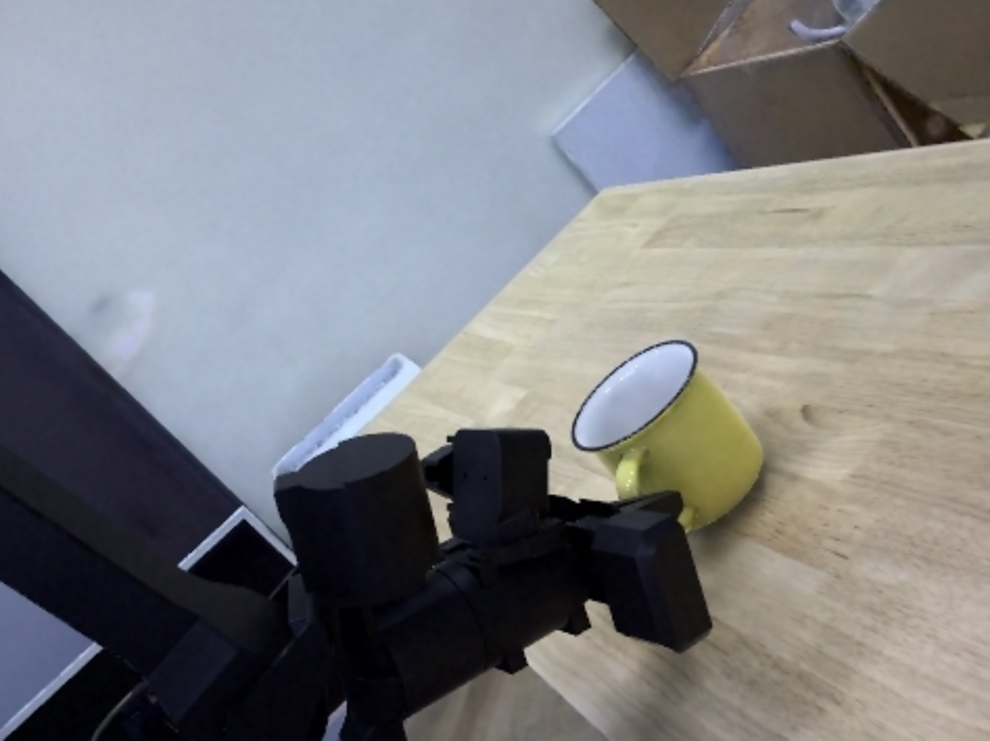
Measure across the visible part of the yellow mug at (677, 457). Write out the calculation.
Physical size: about 11.9 cm
Opposite edges: (616, 369), (718, 517)
Size in the image = sqrt((718 - 616)^2 + (517 - 369)^2) = 180 px
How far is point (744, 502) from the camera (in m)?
0.66
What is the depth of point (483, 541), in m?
0.54
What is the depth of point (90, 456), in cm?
210.9
